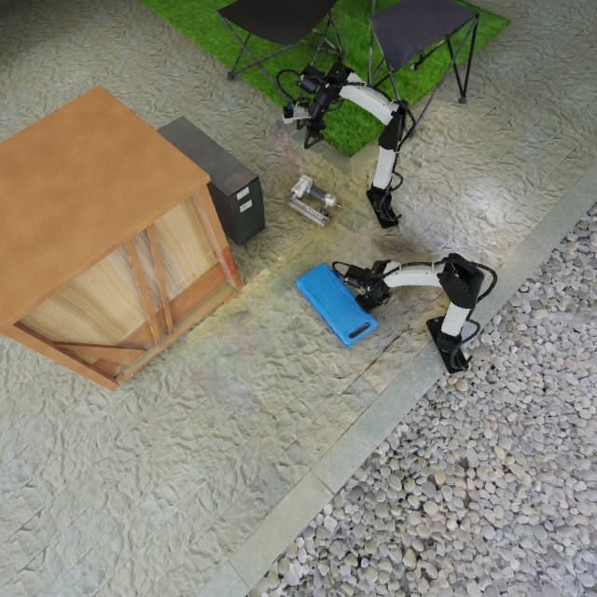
The straight-line distance between the blue bit case at (339, 310) and the wooden crate at (83, 180) is 0.86 metres.
The image puts the nail gun at (306, 186) at a depth of 1.69 metres.
distance from the folding camp furniture at (403, 36) to the nail gun at (306, 186) is roughly 0.69 metres
The camping stool at (286, 13) is more remote from the camera than the blue bit case at (339, 310) by 0.43 metres.
